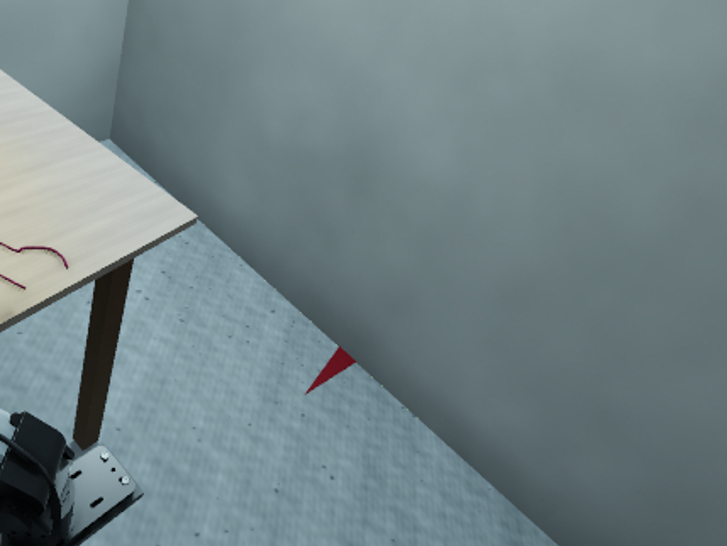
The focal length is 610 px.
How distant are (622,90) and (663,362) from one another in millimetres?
622

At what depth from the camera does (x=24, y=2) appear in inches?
66.86

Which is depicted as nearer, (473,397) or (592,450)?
(592,450)

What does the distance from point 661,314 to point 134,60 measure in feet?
6.06

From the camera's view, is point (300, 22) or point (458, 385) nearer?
point (300, 22)

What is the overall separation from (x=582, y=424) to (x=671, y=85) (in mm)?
866

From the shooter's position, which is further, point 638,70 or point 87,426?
point 87,426

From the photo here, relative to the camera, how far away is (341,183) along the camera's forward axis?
1783 millimetres

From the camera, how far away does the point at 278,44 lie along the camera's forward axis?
5.620 feet

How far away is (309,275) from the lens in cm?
200.6

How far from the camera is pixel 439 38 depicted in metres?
1.45

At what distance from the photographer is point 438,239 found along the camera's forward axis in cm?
167.2

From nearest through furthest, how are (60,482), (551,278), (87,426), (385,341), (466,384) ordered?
1. (60,482)
2. (87,426)
3. (551,278)
4. (466,384)
5. (385,341)

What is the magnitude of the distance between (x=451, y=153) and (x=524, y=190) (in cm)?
20.3

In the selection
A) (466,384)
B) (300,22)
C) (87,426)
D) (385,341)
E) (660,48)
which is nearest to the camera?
(660,48)

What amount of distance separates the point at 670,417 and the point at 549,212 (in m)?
0.55

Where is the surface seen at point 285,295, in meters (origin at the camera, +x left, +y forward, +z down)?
(0.277, 2.111, 0.078)

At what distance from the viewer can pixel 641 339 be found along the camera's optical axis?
4.834 feet

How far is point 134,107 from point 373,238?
43.75 inches

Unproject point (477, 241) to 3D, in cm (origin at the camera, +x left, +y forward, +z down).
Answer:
(-29.1, 160.8, -8.5)

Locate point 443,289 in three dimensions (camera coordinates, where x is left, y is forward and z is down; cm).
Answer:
(-21.8, 172.7, 4.2)

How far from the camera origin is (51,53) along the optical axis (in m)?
1.89

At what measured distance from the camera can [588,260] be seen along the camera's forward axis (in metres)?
1.47
